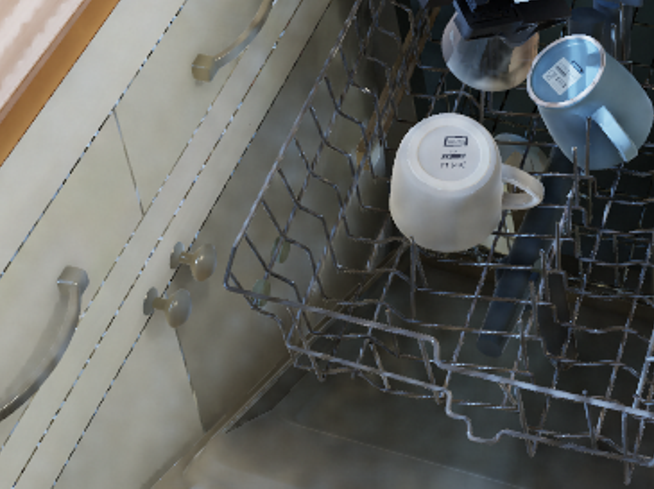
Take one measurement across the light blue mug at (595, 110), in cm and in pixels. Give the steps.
Actual size ~ 12.4 cm
Opposite edges: (547, 46), (632, 159)
Size in the image = sqrt((632 - 547)**2 + (159 - 46)**2) = 141 px
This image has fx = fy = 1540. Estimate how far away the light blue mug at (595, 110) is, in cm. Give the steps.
Depth = focal length * actual size / size in the image = 1540 * 12.4 / 141 = 135.4 cm
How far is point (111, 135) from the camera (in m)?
1.133
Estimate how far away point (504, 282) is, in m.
1.333
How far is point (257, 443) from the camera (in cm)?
131.2
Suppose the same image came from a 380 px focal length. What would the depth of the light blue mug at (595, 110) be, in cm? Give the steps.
Depth = focal length * actual size / size in the image = 380 * 12.4 / 141 = 33.4 cm
